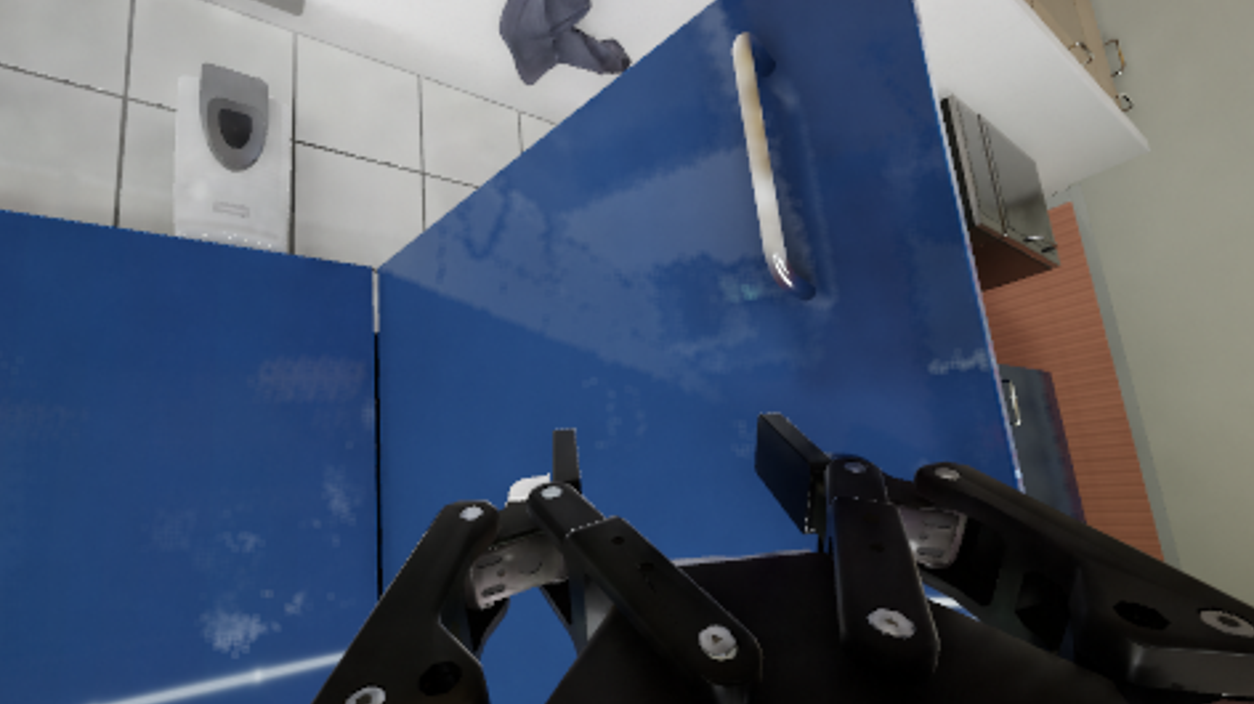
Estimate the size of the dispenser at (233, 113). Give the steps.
Actual size ~ 14.2 cm
Endpoints: (233, 69), (233, 172)
Size in pixels = 172 - 69 = 103 px
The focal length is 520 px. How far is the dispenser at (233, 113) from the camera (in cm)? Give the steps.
Distance = focal length * actual size / size in pixels = 520 * 14.2 / 103 = 71.7 cm
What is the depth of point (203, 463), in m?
0.387
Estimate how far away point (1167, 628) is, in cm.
7.5
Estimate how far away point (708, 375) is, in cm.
23.4
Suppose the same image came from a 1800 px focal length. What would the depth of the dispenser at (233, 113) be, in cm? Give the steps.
Distance = focal length * actual size / size in pixels = 1800 * 14.2 / 103 = 248.2 cm
